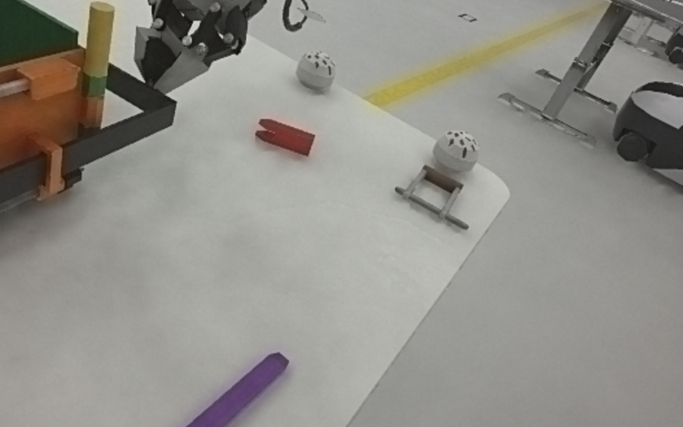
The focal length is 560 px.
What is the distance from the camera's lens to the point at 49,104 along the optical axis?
1.054 ft

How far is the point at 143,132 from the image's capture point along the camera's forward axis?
0.397 metres

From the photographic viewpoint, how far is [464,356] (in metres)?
1.378

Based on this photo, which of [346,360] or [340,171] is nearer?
[346,360]

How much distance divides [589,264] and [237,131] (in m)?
1.675

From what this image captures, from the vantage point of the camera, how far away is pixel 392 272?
447 mm

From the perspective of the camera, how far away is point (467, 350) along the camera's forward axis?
55.06 inches

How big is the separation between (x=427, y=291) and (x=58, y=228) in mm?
273

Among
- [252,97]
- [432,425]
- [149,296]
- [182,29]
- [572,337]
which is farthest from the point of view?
[572,337]

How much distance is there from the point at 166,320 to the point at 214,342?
32mm

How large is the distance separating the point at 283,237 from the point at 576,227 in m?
1.889

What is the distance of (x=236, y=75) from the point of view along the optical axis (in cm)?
62.9

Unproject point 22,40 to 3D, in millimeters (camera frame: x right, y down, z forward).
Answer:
(-205, -111, 336)

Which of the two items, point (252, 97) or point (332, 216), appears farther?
point (252, 97)

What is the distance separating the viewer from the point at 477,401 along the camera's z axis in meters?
1.282

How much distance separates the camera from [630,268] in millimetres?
1995

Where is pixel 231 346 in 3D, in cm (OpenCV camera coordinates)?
(-6.7, 8.0, 33.8)
